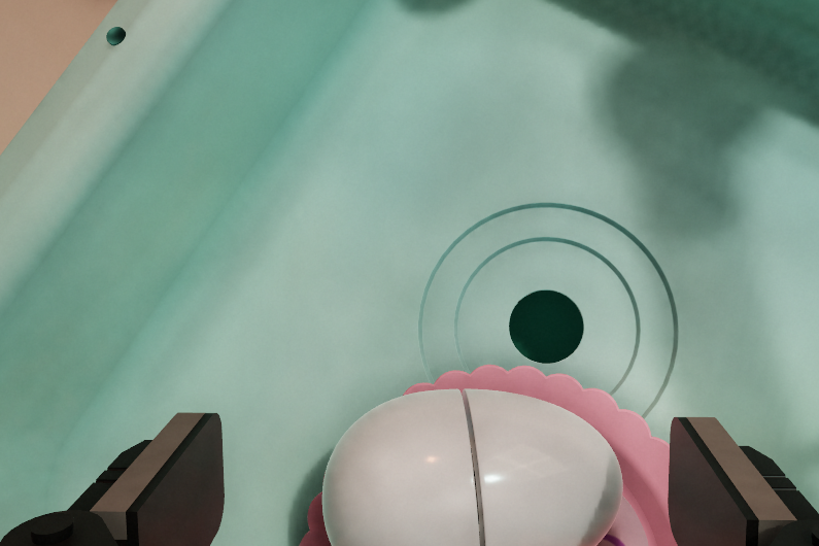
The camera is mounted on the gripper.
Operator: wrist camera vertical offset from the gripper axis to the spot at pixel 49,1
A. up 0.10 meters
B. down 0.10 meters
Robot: A
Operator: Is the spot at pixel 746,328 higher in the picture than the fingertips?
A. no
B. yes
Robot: B
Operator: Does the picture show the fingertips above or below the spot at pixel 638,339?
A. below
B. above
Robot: A
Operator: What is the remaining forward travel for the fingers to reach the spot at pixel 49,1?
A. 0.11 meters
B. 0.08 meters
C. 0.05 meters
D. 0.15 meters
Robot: D
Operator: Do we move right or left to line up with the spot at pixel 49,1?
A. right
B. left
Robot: B
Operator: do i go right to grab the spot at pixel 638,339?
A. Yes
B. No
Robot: A
